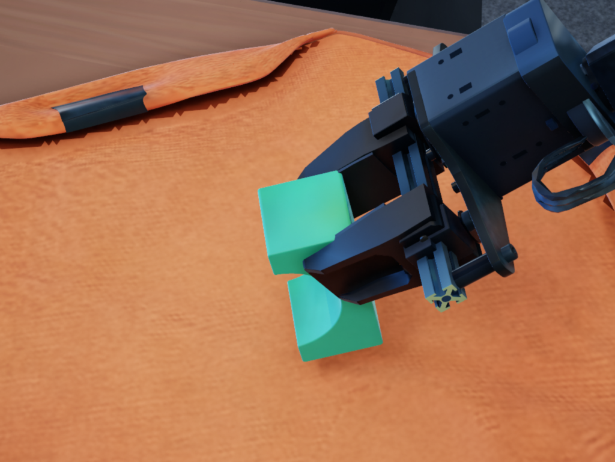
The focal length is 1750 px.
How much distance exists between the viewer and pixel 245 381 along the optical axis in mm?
630

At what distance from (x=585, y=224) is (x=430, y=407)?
0.10 meters

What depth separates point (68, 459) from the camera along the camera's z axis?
0.61 meters

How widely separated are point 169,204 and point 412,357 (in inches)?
4.81

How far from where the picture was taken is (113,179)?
698 millimetres

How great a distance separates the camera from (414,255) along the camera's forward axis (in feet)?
1.80

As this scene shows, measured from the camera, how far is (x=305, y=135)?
709mm

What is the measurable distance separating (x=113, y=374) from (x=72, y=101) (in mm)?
139

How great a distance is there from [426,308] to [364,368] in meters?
0.04

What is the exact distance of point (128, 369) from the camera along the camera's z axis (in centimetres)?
63.6

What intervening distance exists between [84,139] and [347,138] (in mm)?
162

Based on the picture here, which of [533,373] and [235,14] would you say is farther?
[235,14]

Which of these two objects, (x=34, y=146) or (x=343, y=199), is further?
(x=34, y=146)

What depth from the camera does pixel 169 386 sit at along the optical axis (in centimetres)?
63.0

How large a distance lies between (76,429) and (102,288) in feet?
0.21

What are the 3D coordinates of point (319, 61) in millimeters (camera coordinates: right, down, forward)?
(5, -71, 737)

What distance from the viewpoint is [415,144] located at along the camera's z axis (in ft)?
1.90

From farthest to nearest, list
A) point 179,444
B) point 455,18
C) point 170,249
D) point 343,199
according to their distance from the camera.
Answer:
point 455,18, point 170,249, point 179,444, point 343,199

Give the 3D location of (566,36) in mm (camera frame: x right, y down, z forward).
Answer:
(81, -60, 543)

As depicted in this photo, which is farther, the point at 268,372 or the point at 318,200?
the point at 268,372

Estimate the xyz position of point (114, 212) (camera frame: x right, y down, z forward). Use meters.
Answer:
(-0.076, -0.007, 0.687)

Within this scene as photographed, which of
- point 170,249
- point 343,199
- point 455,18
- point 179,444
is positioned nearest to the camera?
point 343,199

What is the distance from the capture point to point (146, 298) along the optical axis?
25.90 inches
